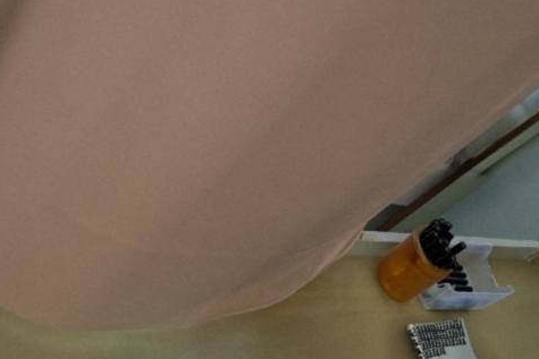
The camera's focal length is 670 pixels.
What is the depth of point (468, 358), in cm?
121.0
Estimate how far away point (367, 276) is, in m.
1.166
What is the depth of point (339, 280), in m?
1.114
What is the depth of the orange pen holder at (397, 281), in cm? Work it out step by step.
Actual size: about 9.1 cm
Opposite edges: (396, 245), (426, 289)
Size in the image = sqrt((426 - 396)^2 + (289 - 245)^2) = 53 px
Depth = focal length * actual size / size in the image = 670 * 9.1 / 53 = 115.0 cm
